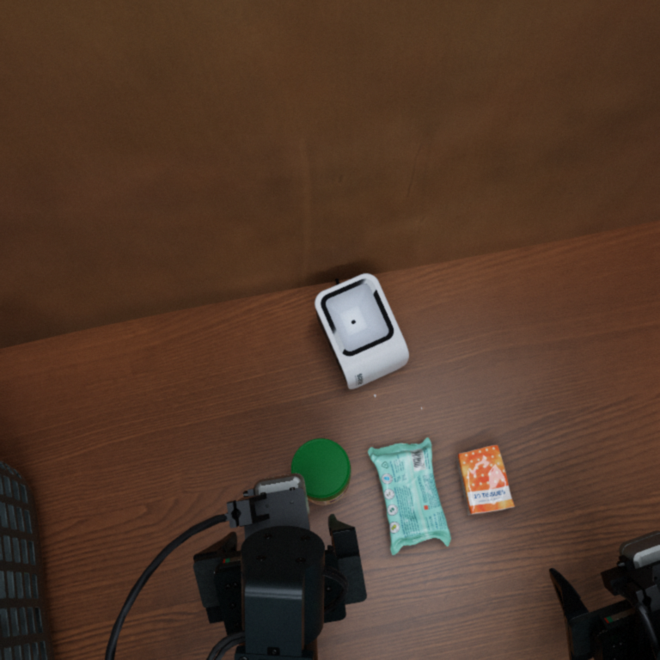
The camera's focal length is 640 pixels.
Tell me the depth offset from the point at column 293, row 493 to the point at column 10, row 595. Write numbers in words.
Two hundred fourteen millimetres.

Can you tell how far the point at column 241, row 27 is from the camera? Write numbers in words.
Four hundred ninety-five millimetres.

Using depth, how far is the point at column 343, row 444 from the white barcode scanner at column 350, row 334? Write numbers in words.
One hundred forty-one millimetres.

